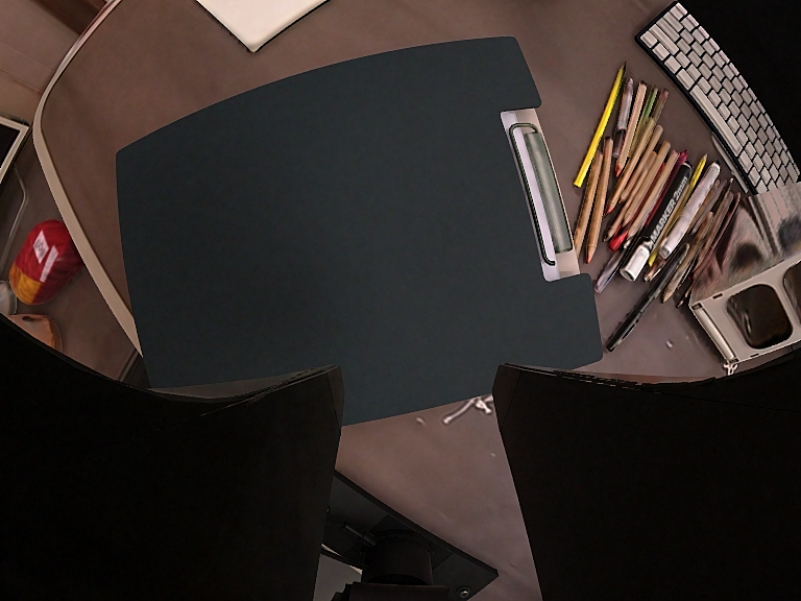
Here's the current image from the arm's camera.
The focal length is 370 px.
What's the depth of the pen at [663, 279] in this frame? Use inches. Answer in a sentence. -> Measured from the camera, the pen at [663, 279] is 11.4 in away.
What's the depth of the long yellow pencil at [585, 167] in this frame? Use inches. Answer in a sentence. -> Measured from the camera, the long yellow pencil at [585, 167] is 11.3 in away.
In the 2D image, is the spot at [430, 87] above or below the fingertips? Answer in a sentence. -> The spot at [430, 87] appears above the fingertips in the 2D image.
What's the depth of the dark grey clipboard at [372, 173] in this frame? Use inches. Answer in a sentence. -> Measured from the camera, the dark grey clipboard at [372, 173] is 8.6 in away.
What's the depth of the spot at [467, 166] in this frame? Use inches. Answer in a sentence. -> Measured from the camera, the spot at [467, 166] is 8.5 in away.
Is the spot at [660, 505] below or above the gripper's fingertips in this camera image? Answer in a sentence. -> The spot at [660, 505] appears below the gripper's fingertips in the camera image.
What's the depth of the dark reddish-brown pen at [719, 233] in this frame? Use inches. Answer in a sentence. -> Measured from the camera, the dark reddish-brown pen at [719, 233] is 11.2 in away.
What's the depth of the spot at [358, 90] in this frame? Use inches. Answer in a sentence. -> Measured from the camera, the spot at [358, 90] is 8.5 in away.
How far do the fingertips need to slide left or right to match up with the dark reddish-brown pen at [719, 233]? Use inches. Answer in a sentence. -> The sideways correction needed to align the end effector with the dark reddish-brown pen at [719, 233] is 13.0 in to the right.
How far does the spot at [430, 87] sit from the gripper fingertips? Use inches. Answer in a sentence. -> The gap from the gripper tips to the spot at [430, 87] is around 7.7 in.
